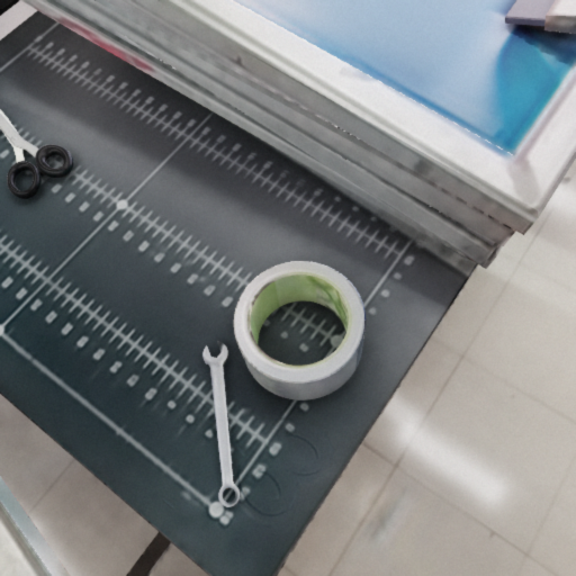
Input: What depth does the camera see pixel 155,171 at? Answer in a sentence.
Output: Its depth is about 0.551 meters.
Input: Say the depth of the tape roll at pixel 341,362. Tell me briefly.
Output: About 0.398 meters.
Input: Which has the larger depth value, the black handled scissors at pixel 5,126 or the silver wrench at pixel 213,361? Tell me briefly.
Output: The black handled scissors.
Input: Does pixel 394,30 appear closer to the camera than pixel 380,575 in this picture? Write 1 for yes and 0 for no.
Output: 1
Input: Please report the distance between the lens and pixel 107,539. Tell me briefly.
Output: 1.167 meters or so.
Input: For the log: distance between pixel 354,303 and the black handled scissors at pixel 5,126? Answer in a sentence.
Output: I'd say 0.429 meters.
